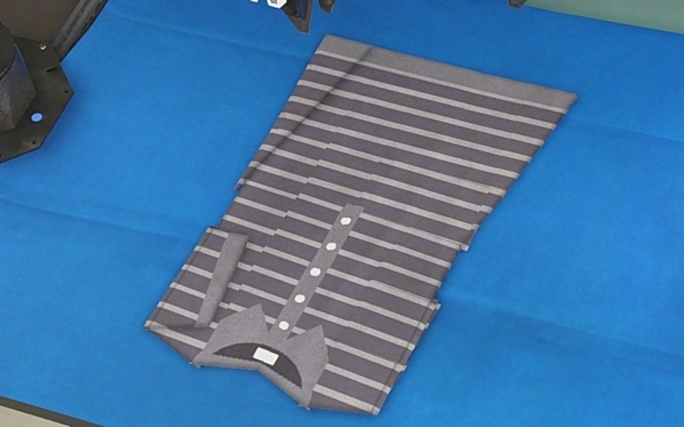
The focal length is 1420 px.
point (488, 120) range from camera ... 157 centimeters
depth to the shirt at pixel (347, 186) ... 153 centimeters
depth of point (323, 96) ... 160 centimeters
